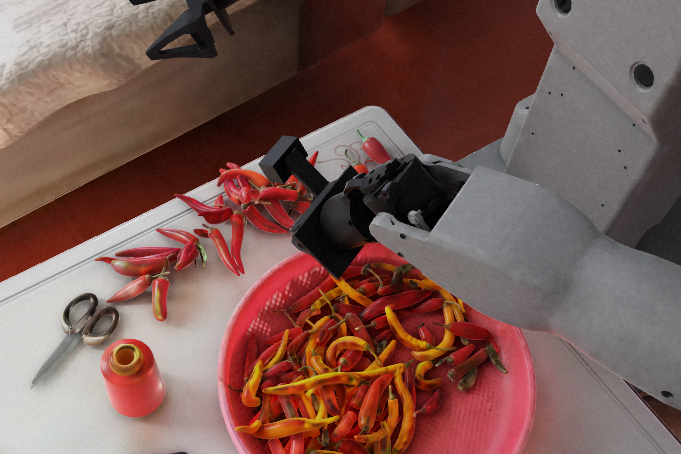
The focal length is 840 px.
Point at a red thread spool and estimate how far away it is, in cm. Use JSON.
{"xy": [131, 376], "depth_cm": 88.1}
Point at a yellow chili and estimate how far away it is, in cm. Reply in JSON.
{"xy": [332, 353], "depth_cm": 98.3}
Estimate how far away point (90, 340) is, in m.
0.987
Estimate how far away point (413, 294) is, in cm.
103.1
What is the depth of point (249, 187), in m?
1.097
